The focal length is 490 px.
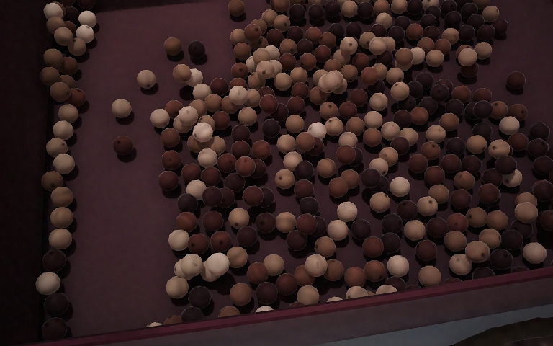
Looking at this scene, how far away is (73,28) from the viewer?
0.222m

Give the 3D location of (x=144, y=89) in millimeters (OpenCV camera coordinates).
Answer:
(-58, -37, 216)

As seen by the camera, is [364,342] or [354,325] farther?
[364,342]

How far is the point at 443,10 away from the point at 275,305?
0.535ft

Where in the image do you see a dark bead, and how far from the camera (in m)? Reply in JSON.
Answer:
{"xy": [125, 143], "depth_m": 0.195}

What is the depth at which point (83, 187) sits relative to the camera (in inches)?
7.63

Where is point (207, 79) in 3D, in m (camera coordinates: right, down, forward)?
(-0.031, -0.042, 0.220)

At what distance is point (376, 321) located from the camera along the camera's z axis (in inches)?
5.89

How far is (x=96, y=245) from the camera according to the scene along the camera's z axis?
7.21 inches

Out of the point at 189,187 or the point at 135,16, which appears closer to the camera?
the point at 189,187

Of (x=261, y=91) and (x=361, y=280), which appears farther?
(x=261, y=91)

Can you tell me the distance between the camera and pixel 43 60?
0.695 feet

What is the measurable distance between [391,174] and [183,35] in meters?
0.115

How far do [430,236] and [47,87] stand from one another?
0.560 ft

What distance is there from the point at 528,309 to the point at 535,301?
15mm

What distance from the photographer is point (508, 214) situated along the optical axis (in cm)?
19.6

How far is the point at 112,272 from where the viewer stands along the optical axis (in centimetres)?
17.9

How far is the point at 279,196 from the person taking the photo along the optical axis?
196 mm
